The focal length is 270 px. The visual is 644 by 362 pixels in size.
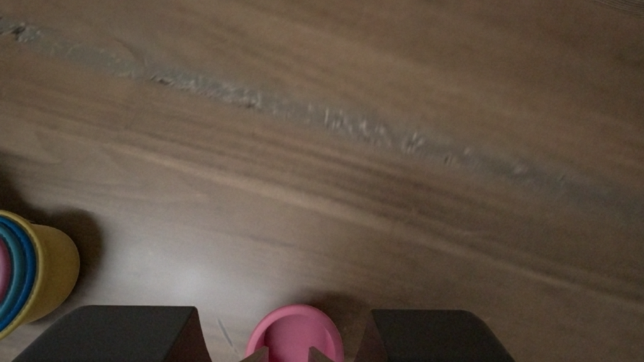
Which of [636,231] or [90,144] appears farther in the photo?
[636,231]

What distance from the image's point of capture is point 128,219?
22.5 cm

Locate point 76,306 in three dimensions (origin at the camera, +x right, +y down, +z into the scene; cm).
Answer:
(-18.7, 9.5, 20.8)

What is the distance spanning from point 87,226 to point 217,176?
0.108 metres

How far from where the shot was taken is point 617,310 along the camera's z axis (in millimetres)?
244

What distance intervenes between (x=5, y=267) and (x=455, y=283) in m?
0.311

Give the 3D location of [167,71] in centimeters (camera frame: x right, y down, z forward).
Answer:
(-14.5, -10.3, 25.7)

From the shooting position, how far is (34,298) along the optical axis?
0.168 m

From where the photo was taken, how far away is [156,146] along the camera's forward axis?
0.788 feet

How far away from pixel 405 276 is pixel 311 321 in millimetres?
87

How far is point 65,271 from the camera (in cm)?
19.7

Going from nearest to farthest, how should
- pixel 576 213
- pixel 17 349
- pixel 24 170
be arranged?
1. pixel 17 349
2. pixel 24 170
3. pixel 576 213

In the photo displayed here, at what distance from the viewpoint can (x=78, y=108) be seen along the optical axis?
0.242 metres

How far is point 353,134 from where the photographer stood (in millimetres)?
259

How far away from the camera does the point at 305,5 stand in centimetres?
28.7

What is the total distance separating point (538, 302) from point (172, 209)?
0.326 m

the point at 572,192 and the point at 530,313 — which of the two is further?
the point at 572,192
